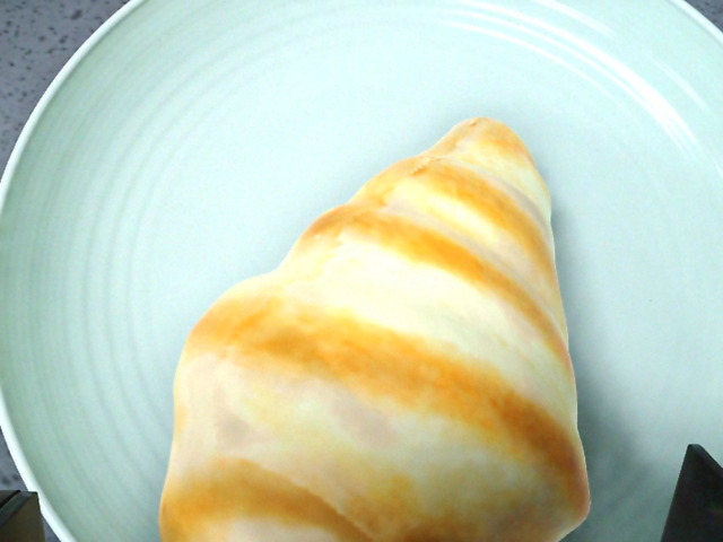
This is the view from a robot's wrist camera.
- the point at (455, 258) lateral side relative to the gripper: right
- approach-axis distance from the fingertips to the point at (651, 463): 47 millimetres
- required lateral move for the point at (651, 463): right
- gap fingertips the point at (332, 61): 139 millimetres
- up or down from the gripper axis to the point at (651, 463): down
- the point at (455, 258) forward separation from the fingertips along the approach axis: 33 millimetres
